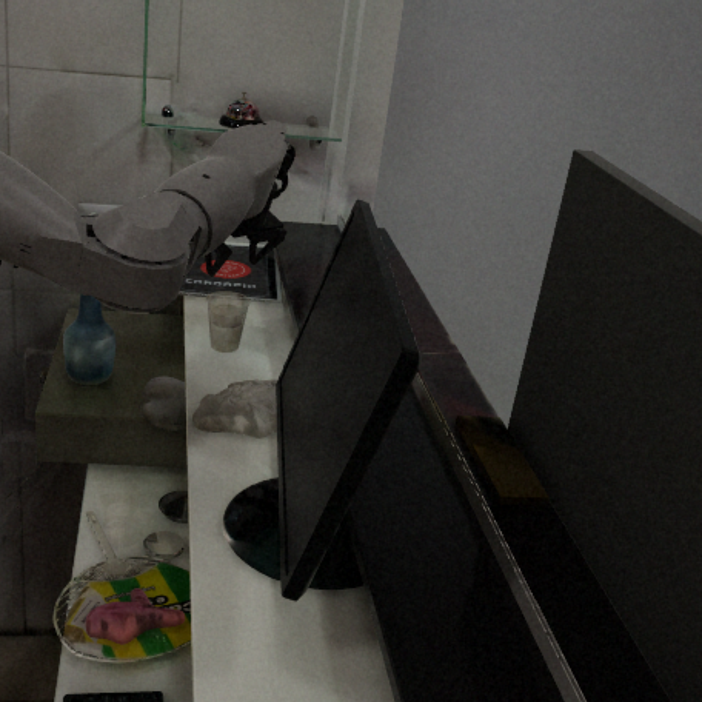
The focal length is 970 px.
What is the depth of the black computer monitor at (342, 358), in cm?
108.8
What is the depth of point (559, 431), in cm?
119.0
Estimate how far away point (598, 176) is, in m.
1.12
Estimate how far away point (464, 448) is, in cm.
129.1
